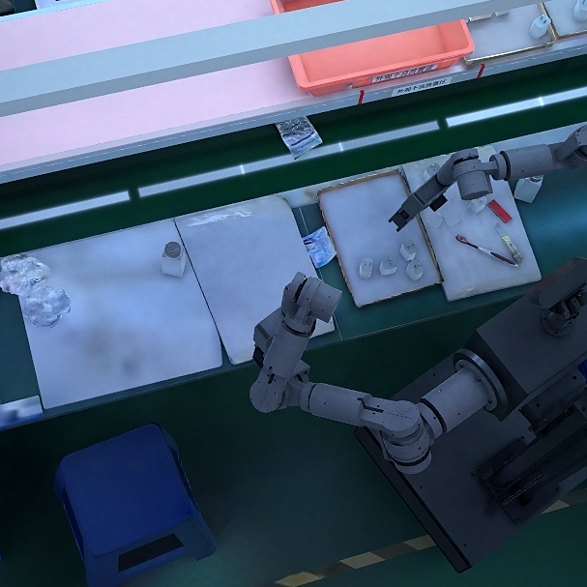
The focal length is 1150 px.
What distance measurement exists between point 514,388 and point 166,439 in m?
1.15

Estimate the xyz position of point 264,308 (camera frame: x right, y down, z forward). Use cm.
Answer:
(-7.7, 3.8, 303.0)

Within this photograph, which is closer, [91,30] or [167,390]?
[91,30]

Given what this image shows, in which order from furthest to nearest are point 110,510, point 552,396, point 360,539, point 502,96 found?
1. point 360,539
2. point 502,96
3. point 110,510
4. point 552,396

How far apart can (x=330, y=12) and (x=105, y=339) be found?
1266 millimetres

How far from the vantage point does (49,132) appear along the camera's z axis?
2.66 m

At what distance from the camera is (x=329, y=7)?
2.02m

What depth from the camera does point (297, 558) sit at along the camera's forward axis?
3.55m

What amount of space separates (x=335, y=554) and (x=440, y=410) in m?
1.24

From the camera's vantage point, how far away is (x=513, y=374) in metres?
2.46

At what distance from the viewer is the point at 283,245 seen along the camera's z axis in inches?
121.85

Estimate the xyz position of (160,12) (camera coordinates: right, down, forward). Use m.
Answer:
(-0.325, -0.686, 2.793)

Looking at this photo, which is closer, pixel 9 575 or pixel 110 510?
pixel 110 510

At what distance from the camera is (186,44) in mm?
1967

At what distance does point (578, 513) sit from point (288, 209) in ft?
4.66

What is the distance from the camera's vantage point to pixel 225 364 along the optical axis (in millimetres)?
2981

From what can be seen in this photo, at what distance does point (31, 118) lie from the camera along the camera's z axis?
8.746 feet
